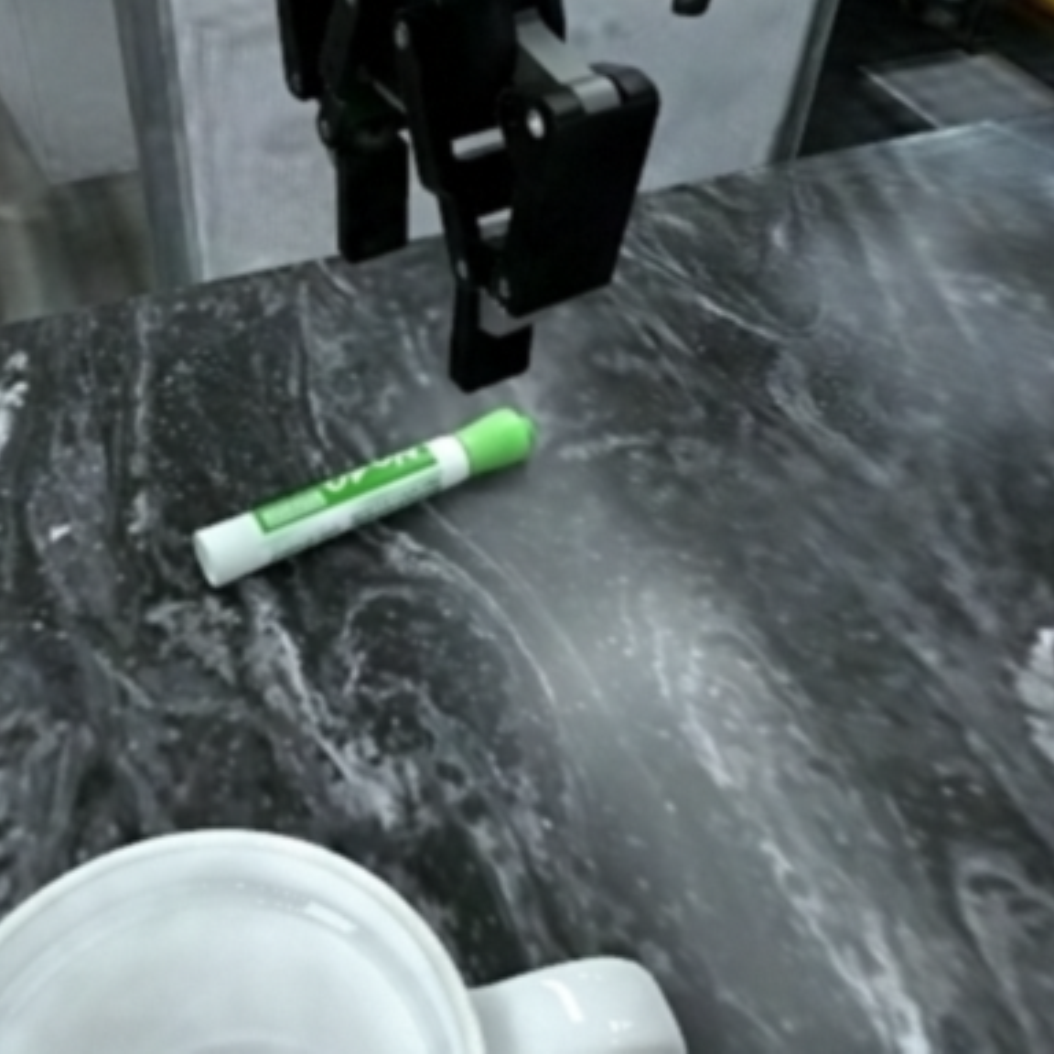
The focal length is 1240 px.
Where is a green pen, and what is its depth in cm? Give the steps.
Position in the image: (311, 517)
Edge pixels: (200, 562), (463, 449)
Span in the image = √((463 - 200)² + (562 - 449)²) = 286 px
Physical span ≈ 9.3 cm
Distance = focal length · physical span / span in the image = 1240 · 9.3 / 286 = 40.3 cm
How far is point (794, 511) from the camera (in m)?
0.42
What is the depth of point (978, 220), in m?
0.55
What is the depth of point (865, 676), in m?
0.37
